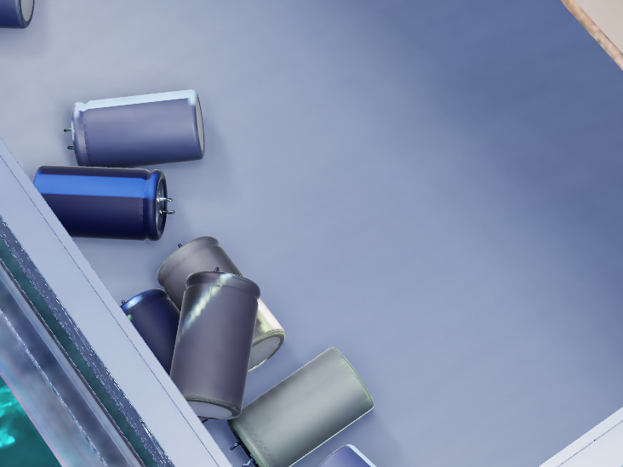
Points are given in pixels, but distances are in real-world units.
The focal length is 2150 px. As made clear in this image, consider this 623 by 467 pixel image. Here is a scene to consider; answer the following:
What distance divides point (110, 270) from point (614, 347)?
0.822 feet

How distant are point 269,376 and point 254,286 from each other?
0.213 feet

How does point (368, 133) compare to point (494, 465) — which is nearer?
point (494, 465)

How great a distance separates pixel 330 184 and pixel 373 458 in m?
0.143

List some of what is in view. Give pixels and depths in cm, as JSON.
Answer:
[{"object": "dark blue capacitor", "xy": [105, 200], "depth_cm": 104.4}, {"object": "shiny grey-green capacitor", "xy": [272, 427], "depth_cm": 99.5}]

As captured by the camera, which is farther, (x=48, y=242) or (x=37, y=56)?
(x=37, y=56)

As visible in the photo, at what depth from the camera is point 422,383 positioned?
1.032m

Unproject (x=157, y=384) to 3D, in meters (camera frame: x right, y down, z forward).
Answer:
(-0.053, 0.052, 0.733)

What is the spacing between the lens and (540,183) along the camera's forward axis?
106.4 cm

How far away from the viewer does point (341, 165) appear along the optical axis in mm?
1077

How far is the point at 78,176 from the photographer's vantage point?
3.449 ft

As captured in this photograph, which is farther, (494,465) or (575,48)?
(575,48)

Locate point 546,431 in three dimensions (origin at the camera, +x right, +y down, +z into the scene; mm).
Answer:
(111, 94, 1018)

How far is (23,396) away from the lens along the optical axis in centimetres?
106.2

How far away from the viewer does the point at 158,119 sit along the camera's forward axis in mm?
1057

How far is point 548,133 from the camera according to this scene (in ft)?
3.520

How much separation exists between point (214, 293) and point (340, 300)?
0.293 feet

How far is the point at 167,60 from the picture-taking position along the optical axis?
1107 mm
